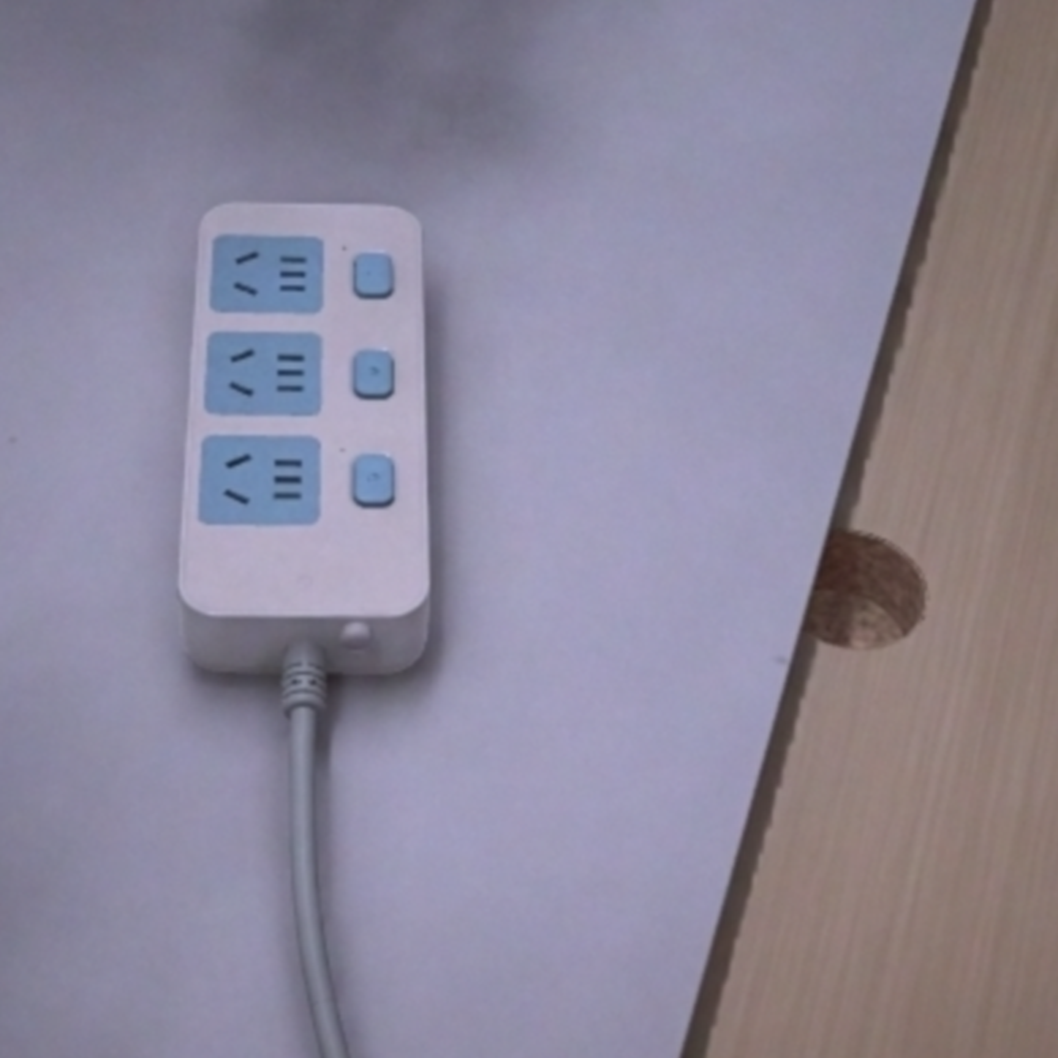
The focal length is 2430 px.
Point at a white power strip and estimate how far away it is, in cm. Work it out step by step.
Pixel: (292, 278)
Endpoints: (185, 461), (426, 461)
Apparent size = 426 − 185 = 241 px
Physical size ≈ 6.9 cm
Depth = focal length × physical size ÷ apparent size = 2430 × 6.9 ÷ 241 = 69.6 cm
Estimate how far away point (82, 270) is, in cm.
77.9
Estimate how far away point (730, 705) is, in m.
0.688
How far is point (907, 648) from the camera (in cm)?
72.9
